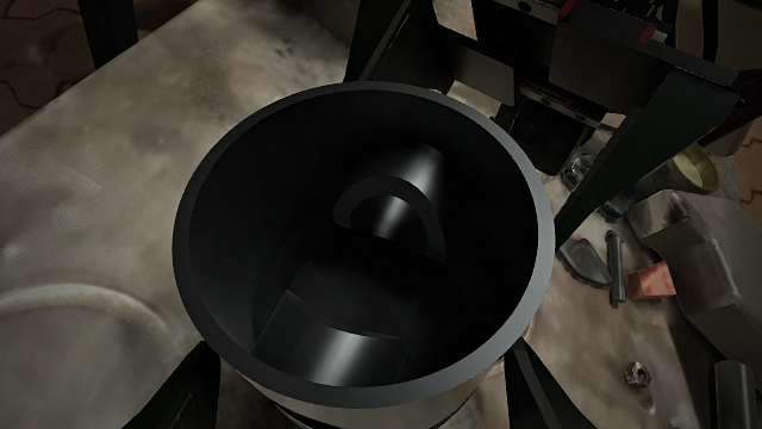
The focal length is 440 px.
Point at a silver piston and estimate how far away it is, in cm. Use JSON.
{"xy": [428, 206], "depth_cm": 15.7}
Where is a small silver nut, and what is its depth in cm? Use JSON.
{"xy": [638, 374], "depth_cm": 29.6}
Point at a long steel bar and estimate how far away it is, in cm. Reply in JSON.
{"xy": [732, 410], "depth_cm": 29.4}
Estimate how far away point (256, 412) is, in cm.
20.6
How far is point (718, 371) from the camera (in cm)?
31.6
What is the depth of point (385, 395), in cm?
9.7
